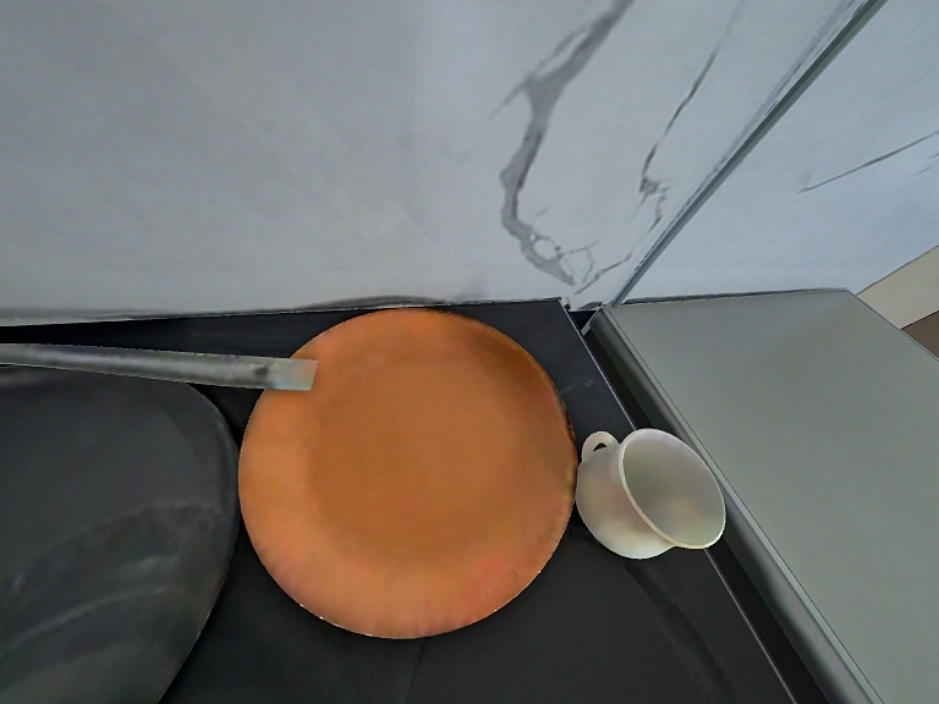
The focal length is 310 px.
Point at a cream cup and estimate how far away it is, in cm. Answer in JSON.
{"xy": [648, 506], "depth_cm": 22.8}
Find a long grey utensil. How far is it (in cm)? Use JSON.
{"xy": [215, 369], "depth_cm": 20.0}
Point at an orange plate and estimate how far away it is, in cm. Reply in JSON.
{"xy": [394, 498], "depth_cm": 20.0}
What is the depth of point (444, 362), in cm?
27.0
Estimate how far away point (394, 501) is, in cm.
19.9
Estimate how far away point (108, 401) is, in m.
0.196
